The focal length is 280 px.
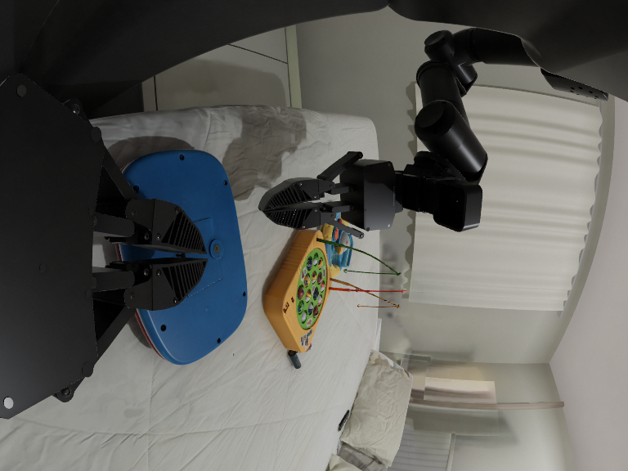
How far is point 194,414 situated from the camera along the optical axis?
9.33 inches

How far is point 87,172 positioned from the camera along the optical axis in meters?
0.06

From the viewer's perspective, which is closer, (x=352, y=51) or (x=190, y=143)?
(x=190, y=143)

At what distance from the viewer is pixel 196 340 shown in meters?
0.21

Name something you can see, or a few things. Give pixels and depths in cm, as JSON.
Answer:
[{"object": "cream pillow", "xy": [377, 408], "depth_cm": 111.9}, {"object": "yellow fishing game", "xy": [292, 267], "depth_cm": 39.6}]

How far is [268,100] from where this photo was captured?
151.4cm

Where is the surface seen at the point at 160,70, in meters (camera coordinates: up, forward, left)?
(0.227, 0.297, 0.212)

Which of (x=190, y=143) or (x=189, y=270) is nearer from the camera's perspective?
(x=189, y=270)

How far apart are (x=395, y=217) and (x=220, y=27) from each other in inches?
68.59

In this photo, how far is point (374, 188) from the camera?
303mm

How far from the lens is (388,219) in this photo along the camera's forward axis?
324mm

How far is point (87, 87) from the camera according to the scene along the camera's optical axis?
24.9cm

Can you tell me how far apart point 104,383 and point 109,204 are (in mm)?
153

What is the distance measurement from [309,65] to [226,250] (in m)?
1.79

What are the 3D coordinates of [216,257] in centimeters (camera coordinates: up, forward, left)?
(-2.0, 23.2, 8.5)

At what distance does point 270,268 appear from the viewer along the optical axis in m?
0.38

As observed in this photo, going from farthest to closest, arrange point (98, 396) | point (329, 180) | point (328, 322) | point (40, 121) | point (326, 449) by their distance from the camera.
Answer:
point (326, 449)
point (328, 322)
point (329, 180)
point (98, 396)
point (40, 121)

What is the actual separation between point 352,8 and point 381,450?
1.47 meters
